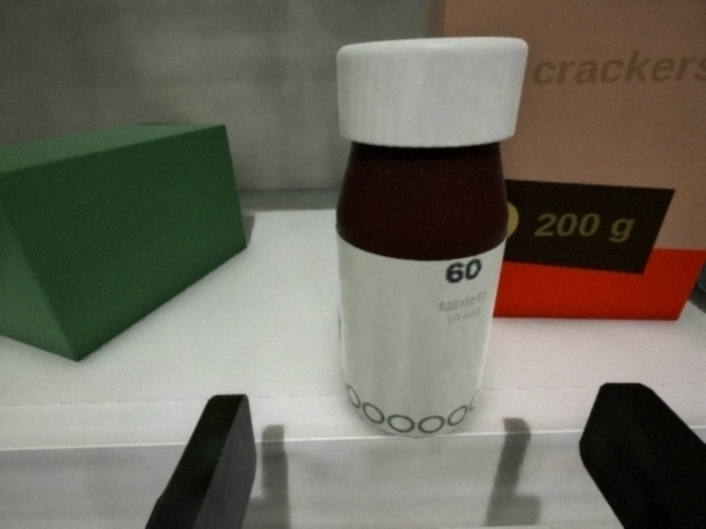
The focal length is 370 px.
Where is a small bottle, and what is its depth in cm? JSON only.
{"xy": [404, 277], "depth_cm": 9.3}
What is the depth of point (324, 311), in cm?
18.7
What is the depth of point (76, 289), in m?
0.153
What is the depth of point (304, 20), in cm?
31.2
